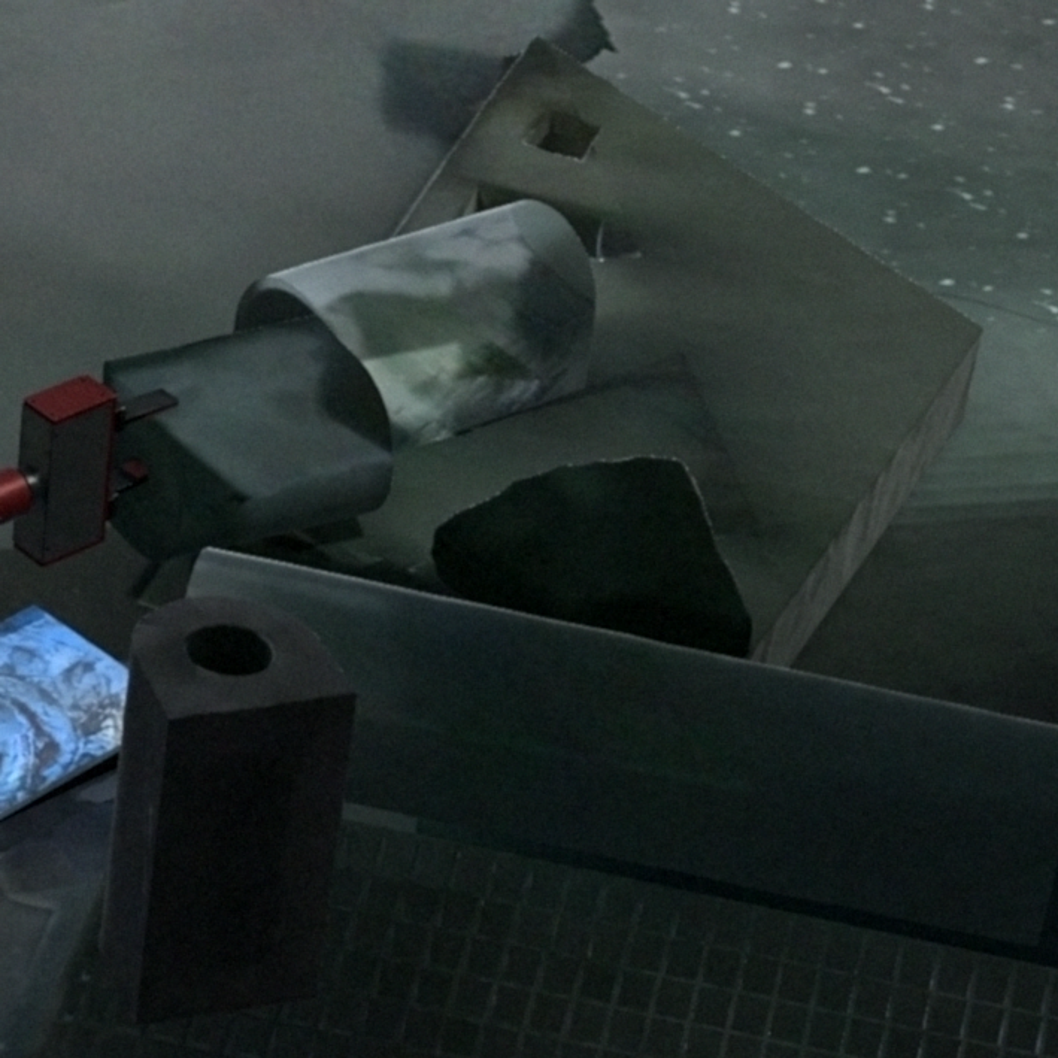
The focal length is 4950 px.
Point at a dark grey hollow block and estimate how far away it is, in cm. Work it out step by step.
Position in the image: (178, 900)
Edges: (205, 1014), (251, 599)
Apparent span = sqrt((251 - 205)^2 + (1014 - 599)^2) = 418 px
True span: about 33.3 cm
Depth = focal length * true span / apparent span = 4950 * 33.3 / 418 = 394.3 cm
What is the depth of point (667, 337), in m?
5.041
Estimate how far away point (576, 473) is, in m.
4.590
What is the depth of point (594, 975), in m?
4.078
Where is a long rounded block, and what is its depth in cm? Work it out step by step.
Position in the image: (681, 725)
Edges: (595, 853), (641, 638)
Apparent span = sqrt((641 - 595)^2 + (853 - 638)^2) = 220 px
True span: about 18.5 cm
Depth = focal length * true span / apparent span = 4950 * 18.5 / 220 = 416.2 cm
